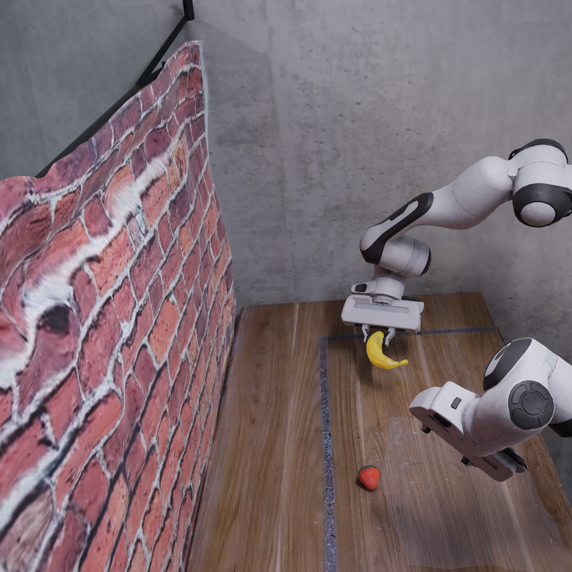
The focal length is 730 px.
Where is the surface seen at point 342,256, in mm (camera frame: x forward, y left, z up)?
(2196, -169, 90)

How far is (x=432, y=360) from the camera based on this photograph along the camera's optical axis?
1902 millimetres

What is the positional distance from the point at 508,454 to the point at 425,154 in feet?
3.544

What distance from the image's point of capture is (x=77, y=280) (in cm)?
102.7

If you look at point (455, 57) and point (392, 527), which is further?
point (455, 57)

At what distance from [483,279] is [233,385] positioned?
848mm

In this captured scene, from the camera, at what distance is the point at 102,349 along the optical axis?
106.0cm

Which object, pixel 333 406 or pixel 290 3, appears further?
pixel 290 3

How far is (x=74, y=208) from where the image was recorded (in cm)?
101.3

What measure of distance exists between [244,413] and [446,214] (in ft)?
2.205

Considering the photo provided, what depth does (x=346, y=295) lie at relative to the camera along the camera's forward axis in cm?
225.2

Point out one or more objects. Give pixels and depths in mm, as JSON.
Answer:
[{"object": "yellow banana", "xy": [384, 360], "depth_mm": 1727}]

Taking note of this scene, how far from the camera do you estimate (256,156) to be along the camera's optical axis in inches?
81.72

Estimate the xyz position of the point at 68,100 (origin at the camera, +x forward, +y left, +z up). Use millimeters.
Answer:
(2034, 608, 518)

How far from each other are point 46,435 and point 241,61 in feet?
4.450

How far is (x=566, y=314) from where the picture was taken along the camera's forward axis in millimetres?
2241

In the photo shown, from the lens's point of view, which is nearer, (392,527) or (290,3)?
(392,527)

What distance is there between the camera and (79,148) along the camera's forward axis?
99.2 centimetres
